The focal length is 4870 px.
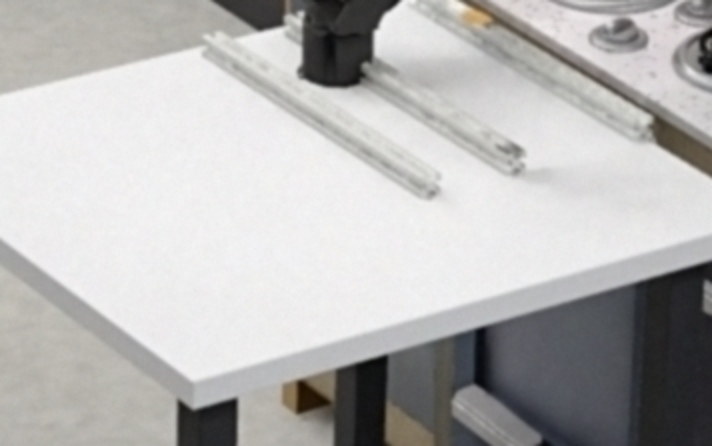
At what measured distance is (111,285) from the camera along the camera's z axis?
3788 mm

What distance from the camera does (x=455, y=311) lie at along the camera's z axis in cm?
377.3

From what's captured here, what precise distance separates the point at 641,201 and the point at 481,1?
1.647 feet

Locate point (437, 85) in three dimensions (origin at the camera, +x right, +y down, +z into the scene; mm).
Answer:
(69, -117, 4146)

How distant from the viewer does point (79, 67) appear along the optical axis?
18.463 feet

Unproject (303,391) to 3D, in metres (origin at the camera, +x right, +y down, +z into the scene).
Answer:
(-0.053, 0.169, 4.922)

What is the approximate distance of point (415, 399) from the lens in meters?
4.689

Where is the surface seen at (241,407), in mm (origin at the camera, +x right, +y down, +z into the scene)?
(-116, 186, 4943)

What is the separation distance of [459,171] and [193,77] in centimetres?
28.3

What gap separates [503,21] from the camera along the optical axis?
4389 mm

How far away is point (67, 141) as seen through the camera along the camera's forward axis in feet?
13.200

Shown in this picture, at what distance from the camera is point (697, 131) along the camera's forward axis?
4172 mm

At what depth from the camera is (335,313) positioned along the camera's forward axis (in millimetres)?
3756

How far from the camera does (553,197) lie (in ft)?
12.971
